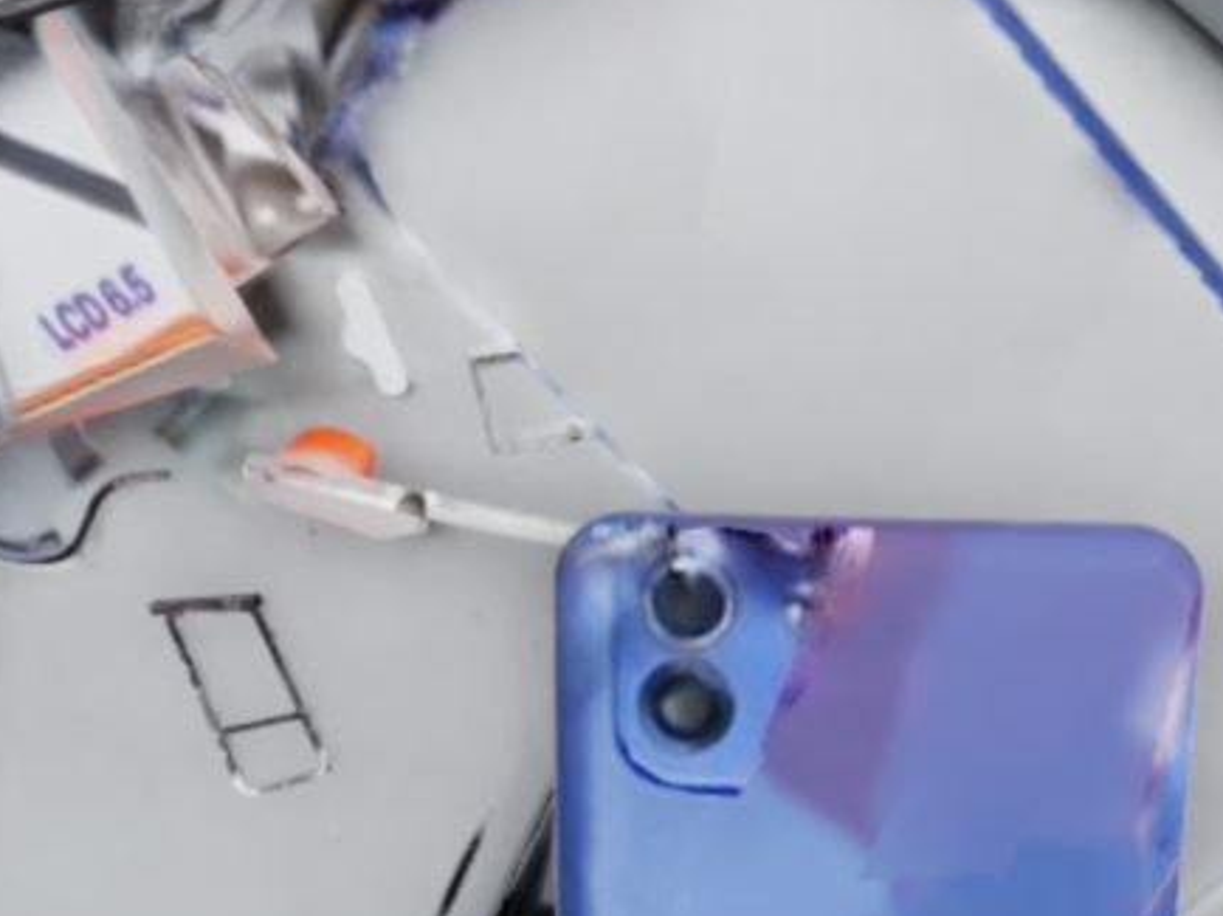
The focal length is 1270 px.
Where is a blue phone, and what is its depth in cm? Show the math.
Location: (877, 773)
Endpoints: (555, 868), (1180, 868)
Apparent size = 1180 − 555 = 625 px
Physical size ≈ 7.4 cm
Distance from the camera = focal length × physical size / apparent size = 1270 × 7.4 / 625 = 15.0 cm
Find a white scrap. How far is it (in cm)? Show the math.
Location: (373, 348)
Endpoints: (346, 273), (397, 394)
Apparent size = √((397 − 346)² + (394 − 273)²) = 131 px
Physical size ≈ 1.7 cm
Distance from the camera = focal length × physical size / apparent size = 1270 × 1.7 / 131 = 16.5 cm
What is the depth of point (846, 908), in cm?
15.0
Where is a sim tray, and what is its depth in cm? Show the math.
Location: (243, 601)
Endpoints: (203, 597), (281, 786)
Apparent size = √((281 − 203)² + (786 − 597)²) = 204 px
Physical size ≈ 3.1 cm
Distance from the camera = focal length × physical size / apparent size = 1270 × 3.1 / 204 = 19.3 cm
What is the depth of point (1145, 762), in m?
0.147
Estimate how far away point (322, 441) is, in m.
0.173
